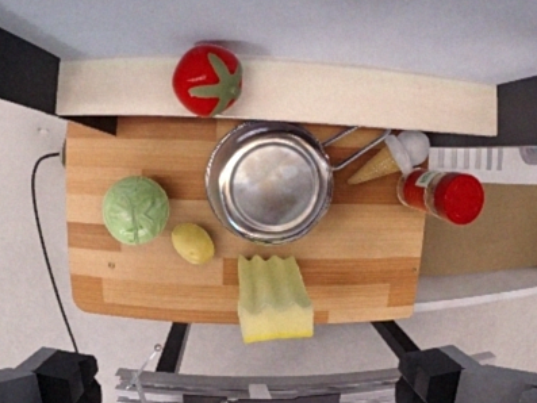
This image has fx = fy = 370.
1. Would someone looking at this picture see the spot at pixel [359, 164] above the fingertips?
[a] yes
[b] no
a
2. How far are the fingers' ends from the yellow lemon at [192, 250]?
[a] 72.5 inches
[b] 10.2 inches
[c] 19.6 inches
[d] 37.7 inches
b
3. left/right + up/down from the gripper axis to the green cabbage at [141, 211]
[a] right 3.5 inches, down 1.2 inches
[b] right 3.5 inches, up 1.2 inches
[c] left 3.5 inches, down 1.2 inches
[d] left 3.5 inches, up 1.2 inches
d
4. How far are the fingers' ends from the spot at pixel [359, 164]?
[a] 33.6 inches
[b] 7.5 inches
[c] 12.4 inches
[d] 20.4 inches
c
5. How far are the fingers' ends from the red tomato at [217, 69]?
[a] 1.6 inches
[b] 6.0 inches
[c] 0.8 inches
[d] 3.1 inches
b
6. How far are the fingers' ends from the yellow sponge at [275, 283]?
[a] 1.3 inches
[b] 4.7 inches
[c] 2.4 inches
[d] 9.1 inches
d
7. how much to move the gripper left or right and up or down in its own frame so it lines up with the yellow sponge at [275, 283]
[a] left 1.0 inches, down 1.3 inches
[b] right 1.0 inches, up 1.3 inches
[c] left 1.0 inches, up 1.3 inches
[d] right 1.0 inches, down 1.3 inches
d
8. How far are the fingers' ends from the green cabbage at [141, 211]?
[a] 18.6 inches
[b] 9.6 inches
b
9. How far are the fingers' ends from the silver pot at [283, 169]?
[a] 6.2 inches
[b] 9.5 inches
b
